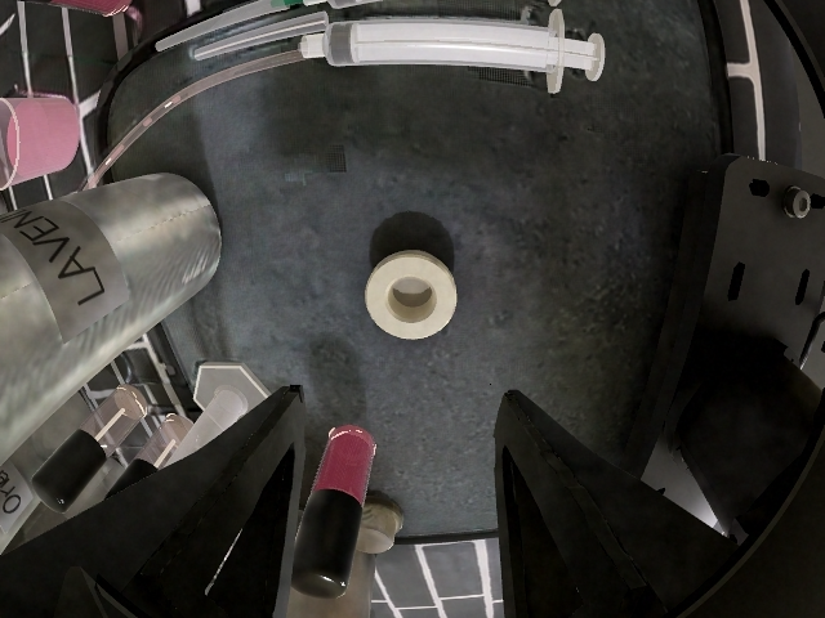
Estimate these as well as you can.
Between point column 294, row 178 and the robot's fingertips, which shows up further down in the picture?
The robot's fingertips.
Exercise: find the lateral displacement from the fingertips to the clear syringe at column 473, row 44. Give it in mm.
23 mm to the right.
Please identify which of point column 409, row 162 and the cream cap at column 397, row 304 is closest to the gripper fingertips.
The cream cap at column 397, row 304.
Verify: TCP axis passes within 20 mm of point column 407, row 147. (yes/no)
No.
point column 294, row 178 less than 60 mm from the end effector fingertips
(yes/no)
No.
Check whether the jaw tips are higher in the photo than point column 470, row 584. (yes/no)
Yes.
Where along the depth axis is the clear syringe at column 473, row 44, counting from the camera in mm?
122 mm.
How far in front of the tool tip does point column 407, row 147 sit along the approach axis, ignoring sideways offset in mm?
91 mm.
